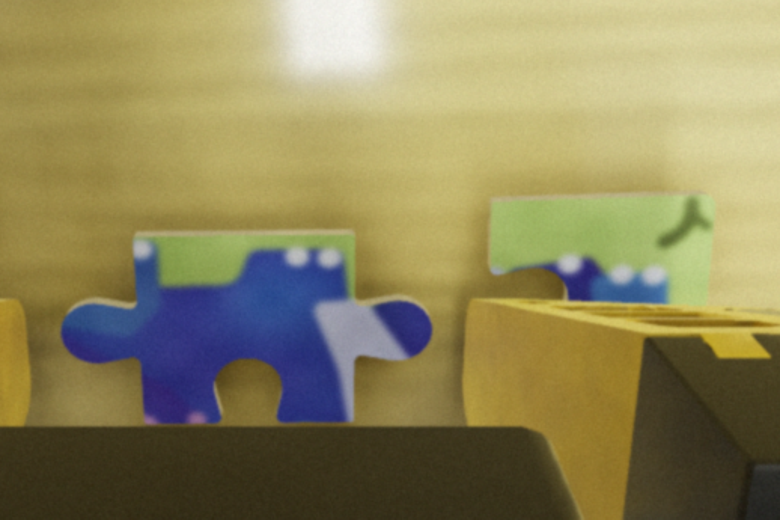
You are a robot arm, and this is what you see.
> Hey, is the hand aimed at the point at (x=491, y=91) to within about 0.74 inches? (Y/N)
N.
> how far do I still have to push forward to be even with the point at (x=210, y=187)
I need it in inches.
0.4 inches.
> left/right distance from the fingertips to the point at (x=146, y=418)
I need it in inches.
Left by 0.6 inches.
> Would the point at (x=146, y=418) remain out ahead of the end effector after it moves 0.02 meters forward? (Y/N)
N.
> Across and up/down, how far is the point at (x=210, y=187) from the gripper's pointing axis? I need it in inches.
Left by 0.2 inches and up by 0.7 inches.
